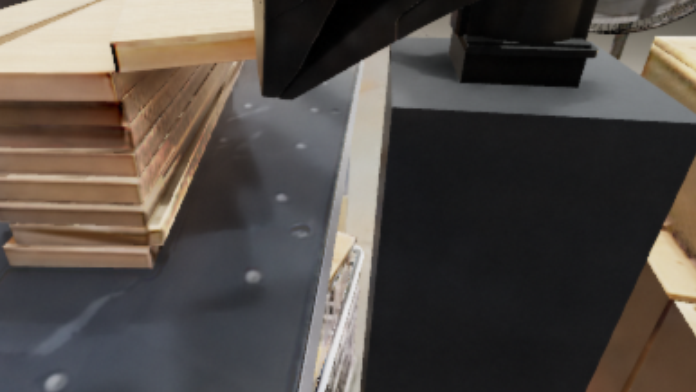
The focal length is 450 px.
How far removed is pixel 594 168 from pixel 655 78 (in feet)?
3.000

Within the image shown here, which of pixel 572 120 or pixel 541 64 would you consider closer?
pixel 572 120

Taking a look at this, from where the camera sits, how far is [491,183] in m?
0.256

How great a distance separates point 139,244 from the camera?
256 millimetres

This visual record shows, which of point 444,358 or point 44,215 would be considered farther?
point 444,358

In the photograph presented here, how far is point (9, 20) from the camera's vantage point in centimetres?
40.5

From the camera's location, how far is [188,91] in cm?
31.8

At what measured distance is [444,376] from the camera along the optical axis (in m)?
0.345

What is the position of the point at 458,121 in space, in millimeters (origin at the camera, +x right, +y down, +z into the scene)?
(52, -39, 237)

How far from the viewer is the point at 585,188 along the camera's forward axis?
25.4cm

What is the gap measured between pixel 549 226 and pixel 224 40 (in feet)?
0.649

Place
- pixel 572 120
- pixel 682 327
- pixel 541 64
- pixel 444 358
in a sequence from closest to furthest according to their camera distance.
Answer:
pixel 572 120 < pixel 541 64 < pixel 444 358 < pixel 682 327

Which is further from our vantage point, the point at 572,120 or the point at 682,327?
the point at 682,327

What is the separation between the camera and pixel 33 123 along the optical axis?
0.213 metres

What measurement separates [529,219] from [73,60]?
25.6cm

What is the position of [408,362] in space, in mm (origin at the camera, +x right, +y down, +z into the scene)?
(37, 113, 341)

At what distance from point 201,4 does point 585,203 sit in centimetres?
24.1

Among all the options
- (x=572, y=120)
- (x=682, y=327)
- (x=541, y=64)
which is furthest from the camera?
(x=682, y=327)

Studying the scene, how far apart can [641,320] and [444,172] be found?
2.454 ft

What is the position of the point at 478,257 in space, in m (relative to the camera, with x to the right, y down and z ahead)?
(0.071, 0.033, 0.284)

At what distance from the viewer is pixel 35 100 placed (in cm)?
20.2

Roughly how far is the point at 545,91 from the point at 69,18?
0.312 metres

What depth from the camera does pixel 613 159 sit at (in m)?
0.244
